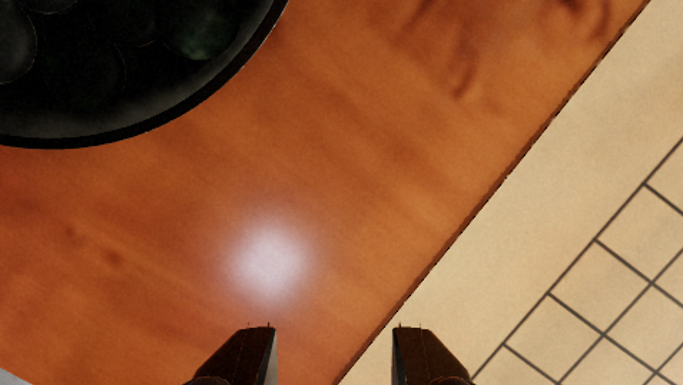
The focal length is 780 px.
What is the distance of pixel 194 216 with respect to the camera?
0.25 metres

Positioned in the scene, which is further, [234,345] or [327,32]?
[327,32]

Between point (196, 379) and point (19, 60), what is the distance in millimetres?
93

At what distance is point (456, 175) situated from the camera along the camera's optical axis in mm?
247

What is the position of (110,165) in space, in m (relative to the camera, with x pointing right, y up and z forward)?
(-0.073, 0.008, 0.248)

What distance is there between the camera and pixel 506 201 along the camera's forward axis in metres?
0.25

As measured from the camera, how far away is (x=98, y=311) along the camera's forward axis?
10.28 inches

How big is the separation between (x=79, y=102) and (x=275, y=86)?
0.214ft

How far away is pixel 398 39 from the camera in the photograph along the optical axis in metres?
0.24

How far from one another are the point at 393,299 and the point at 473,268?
0.03 meters

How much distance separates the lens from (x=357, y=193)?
249 millimetres

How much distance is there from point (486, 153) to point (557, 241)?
0.04 meters

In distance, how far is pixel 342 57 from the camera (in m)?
0.24

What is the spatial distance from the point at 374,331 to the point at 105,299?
0.09 metres

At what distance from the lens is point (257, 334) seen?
0.17 metres

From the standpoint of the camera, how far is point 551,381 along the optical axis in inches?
10.07

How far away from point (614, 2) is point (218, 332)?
16.4 cm

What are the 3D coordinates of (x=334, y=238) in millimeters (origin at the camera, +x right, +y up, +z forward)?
(-2, -15, 253)

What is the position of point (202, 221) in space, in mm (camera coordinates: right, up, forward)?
(-45, -9, 252)
